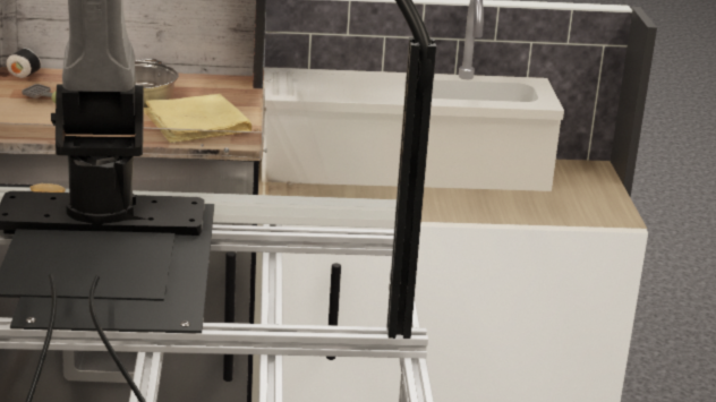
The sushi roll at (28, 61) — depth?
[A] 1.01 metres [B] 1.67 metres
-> B
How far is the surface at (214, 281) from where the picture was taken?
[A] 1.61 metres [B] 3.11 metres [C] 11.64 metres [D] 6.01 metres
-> A
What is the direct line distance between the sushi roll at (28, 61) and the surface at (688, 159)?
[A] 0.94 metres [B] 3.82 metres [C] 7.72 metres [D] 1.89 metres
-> D
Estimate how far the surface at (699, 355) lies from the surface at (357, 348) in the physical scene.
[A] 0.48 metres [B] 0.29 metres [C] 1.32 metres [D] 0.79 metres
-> C
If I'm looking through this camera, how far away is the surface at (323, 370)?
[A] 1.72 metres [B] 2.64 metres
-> A
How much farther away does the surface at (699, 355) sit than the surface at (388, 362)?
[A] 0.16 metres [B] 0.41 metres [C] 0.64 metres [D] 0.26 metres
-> C
